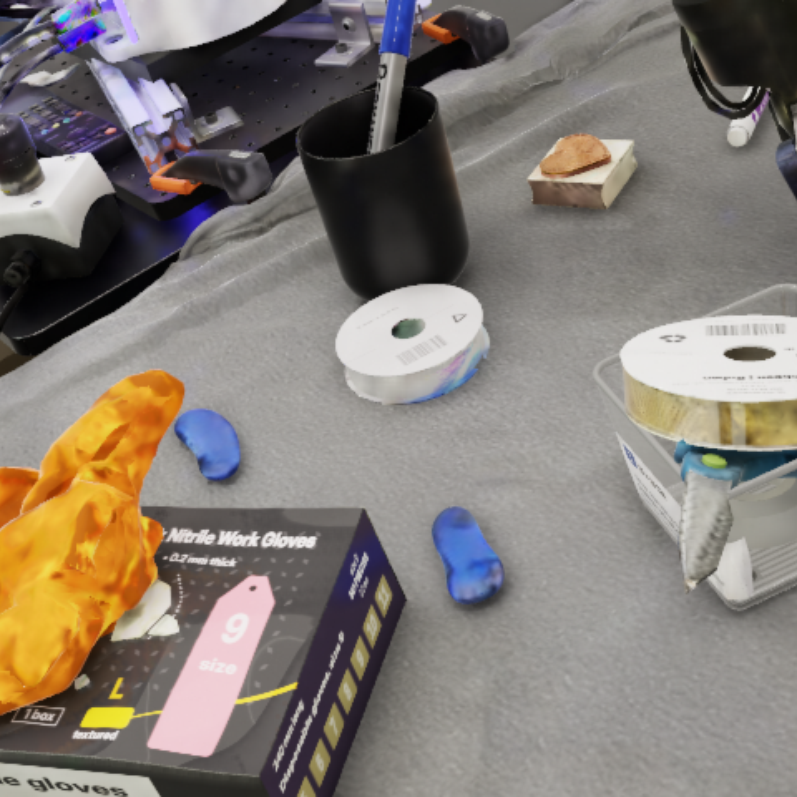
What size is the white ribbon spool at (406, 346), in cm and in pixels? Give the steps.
True span ≈ 7.7 cm
Edge pixels: (345, 367), (483, 321)
Apparent span = sqrt((483 - 345)^2 + (367 - 321)^2) = 145 px
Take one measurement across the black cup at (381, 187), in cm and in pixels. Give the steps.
True span ≈ 11.9 cm
Edge pixels: (360, 91), (404, 287)
Apparent span = sqrt((404 - 360)^2 + (287 - 91)^2) = 201 px
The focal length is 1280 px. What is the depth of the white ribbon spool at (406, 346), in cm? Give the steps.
Depth = focal length * true span / apparent span = 1280 * 7.7 / 145 = 68.0 cm
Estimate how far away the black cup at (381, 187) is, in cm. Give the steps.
Depth = focal length * true span / apparent span = 1280 * 11.9 / 201 = 75.8 cm
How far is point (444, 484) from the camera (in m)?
0.62
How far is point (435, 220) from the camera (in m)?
0.71
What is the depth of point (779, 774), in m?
0.45
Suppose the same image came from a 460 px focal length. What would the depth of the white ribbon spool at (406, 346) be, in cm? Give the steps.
Depth = focal length * true span / apparent span = 460 * 7.7 / 145 = 24.4 cm
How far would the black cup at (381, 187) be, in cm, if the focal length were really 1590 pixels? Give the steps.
Depth = focal length * true span / apparent span = 1590 * 11.9 / 201 = 94.1 cm
